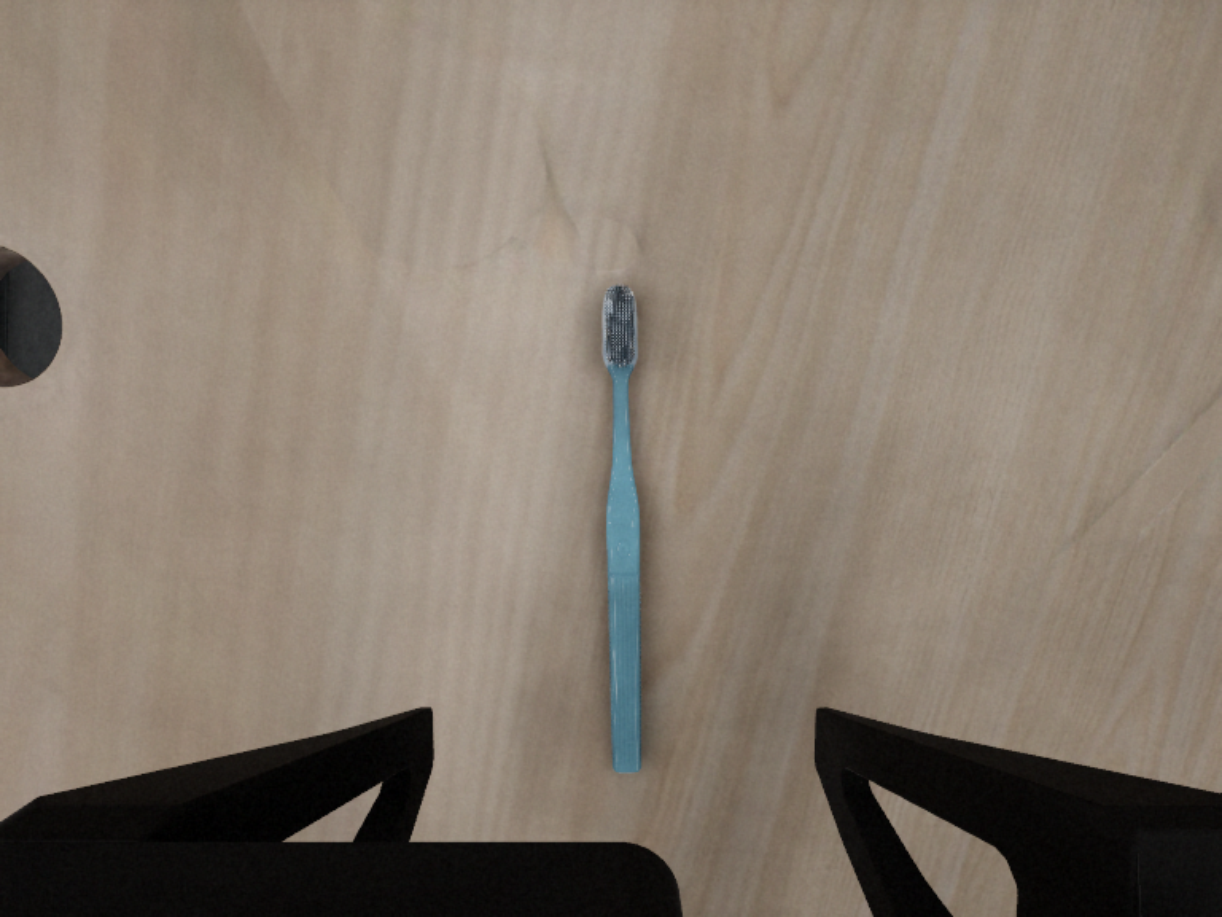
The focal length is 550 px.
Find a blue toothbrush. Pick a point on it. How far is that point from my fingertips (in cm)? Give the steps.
Where the fingertips would meet: pixel (624, 734), depth ≈ 12.9 cm
Blue toothbrush: pixel (624, 559), depth ≈ 20.0 cm
Forward = object depth - fingertip depth = 20.0 - 12.9 = 7.1 cm
Right of the fingertips ≈ 0.2 cm
Down from the fingertips ≈ -2.8 cm
Distance = √(forward² + right² + down²) = √(7.1² + 0.2² + (-2.8)²) = 7.6 cm
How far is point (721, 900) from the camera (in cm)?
22.8
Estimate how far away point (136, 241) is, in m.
0.194
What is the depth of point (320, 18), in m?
0.183
